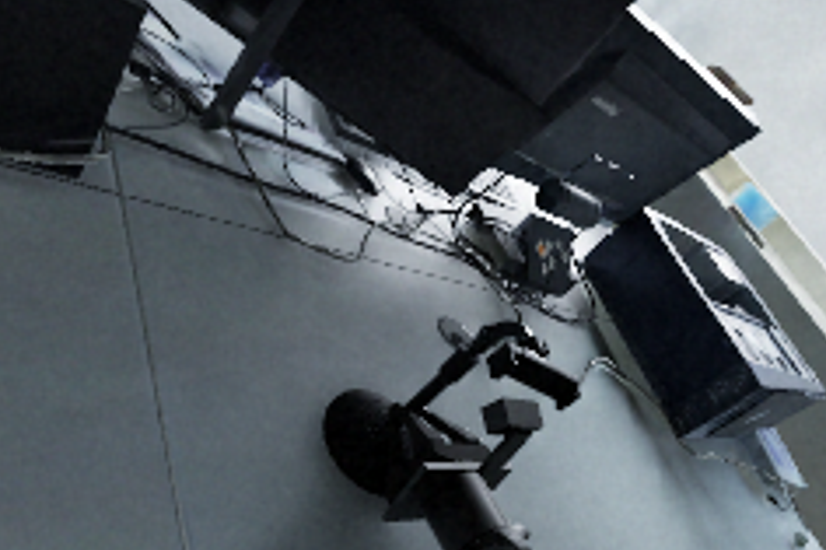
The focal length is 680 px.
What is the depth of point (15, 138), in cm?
53.5
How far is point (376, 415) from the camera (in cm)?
62.4
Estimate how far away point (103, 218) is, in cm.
59.6
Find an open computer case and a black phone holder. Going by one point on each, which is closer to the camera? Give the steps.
Open computer case: at (733, 345), depth ≈ 109.1 cm
Black phone holder: at (565, 390), depth ≈ 50.5 cm
Comparison: 50.5 < 109.1
Closer to the camera: black phone holder
